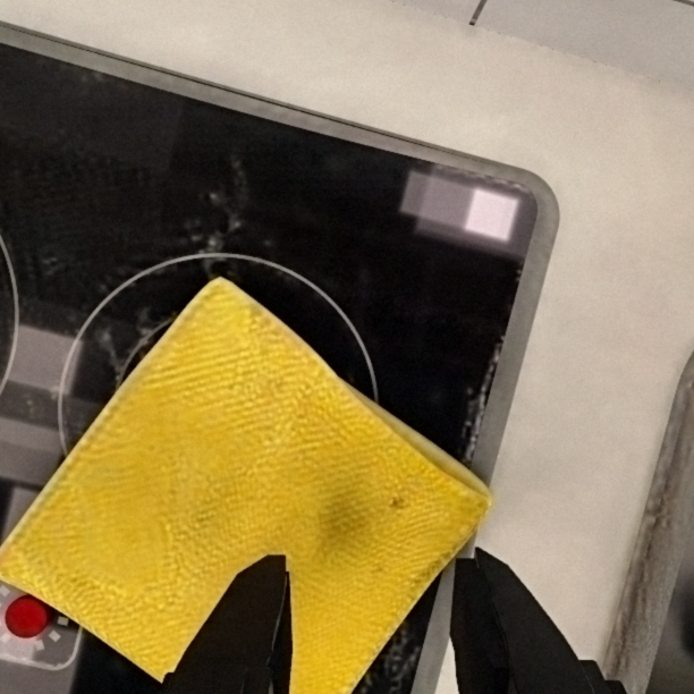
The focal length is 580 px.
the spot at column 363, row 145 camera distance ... 167 mm
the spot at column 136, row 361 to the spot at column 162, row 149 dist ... 60 mm
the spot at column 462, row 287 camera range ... 170 mm
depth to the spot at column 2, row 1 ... 165 mm
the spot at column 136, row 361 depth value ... 167 mm
